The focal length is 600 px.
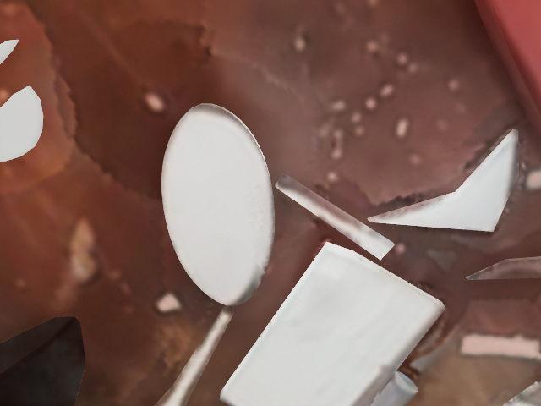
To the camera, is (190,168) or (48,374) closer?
(48,374)

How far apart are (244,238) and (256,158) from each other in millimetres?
22

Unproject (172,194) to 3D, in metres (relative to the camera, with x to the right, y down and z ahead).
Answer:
(-0.026, -0.002, 0.156)

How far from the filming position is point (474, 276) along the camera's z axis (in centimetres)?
16.5

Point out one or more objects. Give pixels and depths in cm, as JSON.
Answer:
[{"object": "foam scrap", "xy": [481, 194], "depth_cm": 15.7}, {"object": "small square white block", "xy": [347, 347], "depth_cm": 16.8}]

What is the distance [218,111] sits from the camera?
15.0cm

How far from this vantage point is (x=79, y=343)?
0.338ft

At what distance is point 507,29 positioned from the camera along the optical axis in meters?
0.137

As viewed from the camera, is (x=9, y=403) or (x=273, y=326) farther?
(x=273, y=326)

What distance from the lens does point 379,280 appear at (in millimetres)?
163

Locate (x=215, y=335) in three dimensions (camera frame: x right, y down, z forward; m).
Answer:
(-0.015, 0.037, 0.169)

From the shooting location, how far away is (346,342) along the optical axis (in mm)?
168

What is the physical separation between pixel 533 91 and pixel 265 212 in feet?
0.235

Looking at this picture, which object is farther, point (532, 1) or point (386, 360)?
point (386, 360)

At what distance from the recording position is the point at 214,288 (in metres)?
0.164

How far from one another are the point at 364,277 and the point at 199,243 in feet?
0.149

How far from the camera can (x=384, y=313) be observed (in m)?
0.165
